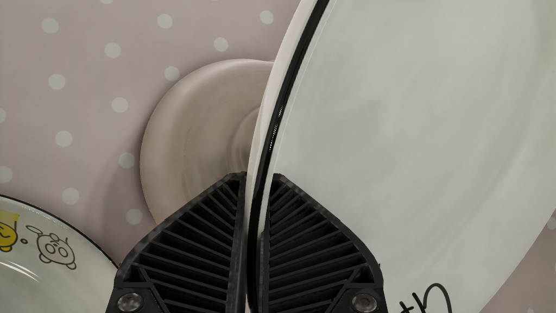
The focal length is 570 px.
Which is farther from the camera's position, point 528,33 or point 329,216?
point 528,33

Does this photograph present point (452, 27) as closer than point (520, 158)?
Yes

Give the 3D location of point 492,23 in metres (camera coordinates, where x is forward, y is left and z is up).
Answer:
(0.212, -0.079, 0.049)

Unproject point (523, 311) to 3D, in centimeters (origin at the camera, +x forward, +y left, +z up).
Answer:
(38.3, -16.4, -10.3)

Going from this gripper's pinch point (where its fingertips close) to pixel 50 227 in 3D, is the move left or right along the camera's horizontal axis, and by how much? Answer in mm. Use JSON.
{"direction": "left", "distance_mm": 102}

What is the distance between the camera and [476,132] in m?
0.241

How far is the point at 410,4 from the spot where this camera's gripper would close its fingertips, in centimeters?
7.9

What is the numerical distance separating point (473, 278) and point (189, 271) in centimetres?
18.2

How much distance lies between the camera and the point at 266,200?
12.3cm

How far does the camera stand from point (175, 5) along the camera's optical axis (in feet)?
1.092

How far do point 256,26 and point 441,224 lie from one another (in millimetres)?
166

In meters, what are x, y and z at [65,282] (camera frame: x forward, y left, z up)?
(0.286, 0.106, -0.063)

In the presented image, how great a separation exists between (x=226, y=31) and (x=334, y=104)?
187mm

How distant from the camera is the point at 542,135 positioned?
26.5 cm

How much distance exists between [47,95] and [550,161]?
255mm

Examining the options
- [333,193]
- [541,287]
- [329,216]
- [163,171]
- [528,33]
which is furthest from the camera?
[541,287]

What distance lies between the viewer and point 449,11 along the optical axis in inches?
7.48

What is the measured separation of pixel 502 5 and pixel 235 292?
0.158 meters

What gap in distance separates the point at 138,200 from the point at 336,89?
0.179m

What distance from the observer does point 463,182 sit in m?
0.253

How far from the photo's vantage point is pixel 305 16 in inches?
4.48

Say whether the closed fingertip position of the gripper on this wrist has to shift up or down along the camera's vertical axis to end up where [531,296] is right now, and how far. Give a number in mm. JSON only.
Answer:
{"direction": "down", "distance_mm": 80}

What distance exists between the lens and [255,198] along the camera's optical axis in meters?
0.122

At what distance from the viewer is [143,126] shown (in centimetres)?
31.9

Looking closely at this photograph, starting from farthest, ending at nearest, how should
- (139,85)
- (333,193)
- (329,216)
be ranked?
1. (139,85)
2. (333,193)
3. (329,216)

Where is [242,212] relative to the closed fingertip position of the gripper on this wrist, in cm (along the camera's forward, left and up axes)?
(-2.1, 0.2, 0.2)

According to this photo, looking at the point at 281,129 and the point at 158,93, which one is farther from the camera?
the point at 158,93
